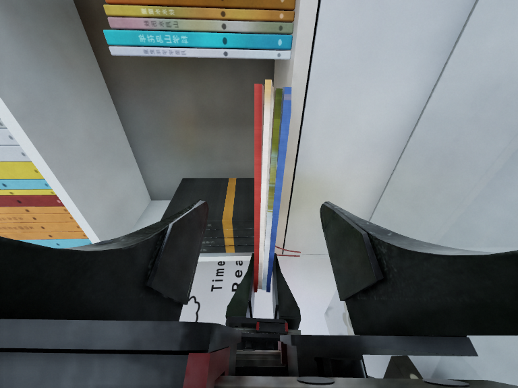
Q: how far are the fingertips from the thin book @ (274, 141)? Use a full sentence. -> The Euclidean distance from the gripper fingertips to the thin book @ (274, 141) is 5.1 centimeters.
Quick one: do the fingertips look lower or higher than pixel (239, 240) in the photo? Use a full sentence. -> The fingertips are higher in the photo.
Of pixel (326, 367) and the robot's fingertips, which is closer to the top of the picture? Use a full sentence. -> The robot's fingertips are closer to the top edge than pixel (326, 367).
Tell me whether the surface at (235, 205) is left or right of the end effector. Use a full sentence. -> For alignment with the surface at (235, 205), the direction of travel is left.
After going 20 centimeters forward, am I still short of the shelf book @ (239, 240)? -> No.
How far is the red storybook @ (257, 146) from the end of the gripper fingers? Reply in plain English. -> Straight-line range from the fingertips to the red storybook @ (257, 146): 4.7 centimeters.
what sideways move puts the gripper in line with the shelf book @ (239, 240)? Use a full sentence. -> To be in line with the shelf book @ (239, 240), the fingertips should slide 4.5 centimeters to the left.
